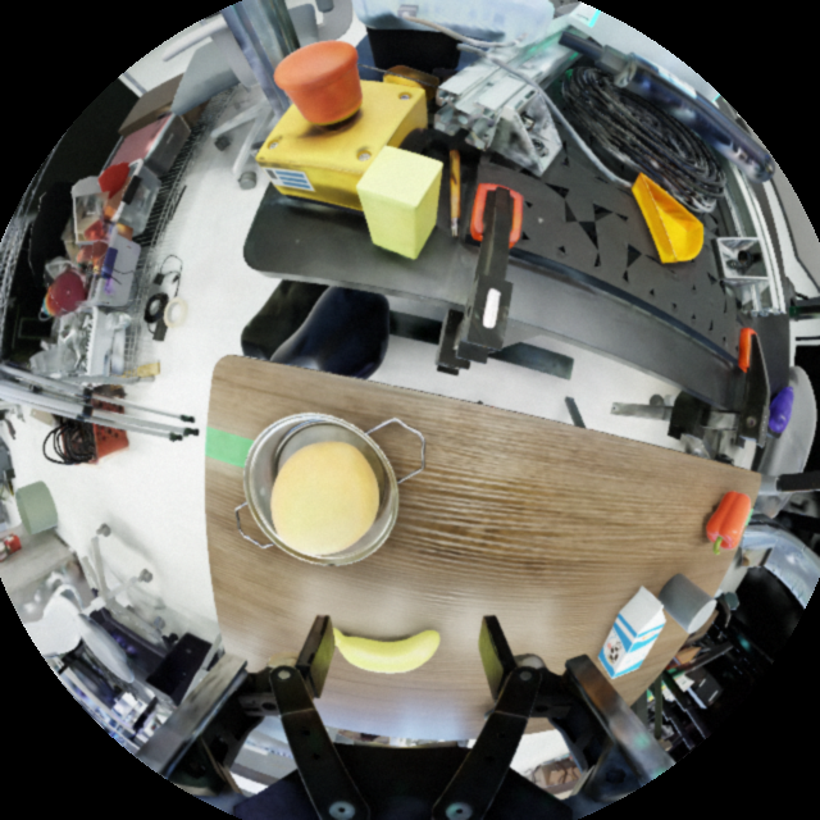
Operator: Robot, how far forward along the approach axis is the blue white milk carton at (641, 611) from your fingertips?
Robot: 7 centimetres
Operator: In a straight line, how far is the red pepper from the fingertips?
Robot: 33 centimetres
Operator: How should I move — left/right, up/down — so the gripper aims at the yellow banana?
Robot: 3 centimetres to the left, then 10 centimetres down
Operator: I need to line up with the blue white milk carton at (641, 611). How far sideways?
Robot: 23 centimetres to the right
Operator: For this image, determine the depth of the yellow banana.
Robot: 19 centimetres
Operator: Say how the jaws should travel, in their own frame, to arrive at the spot at (574, 427).
Robot: 12 centimetres to the right, then 9 centimetres up, then 7 centimetres forward
Operator: does the gripper need to shift right to line up with the spot at (748, 356)
Yes or no?
Robot: yes
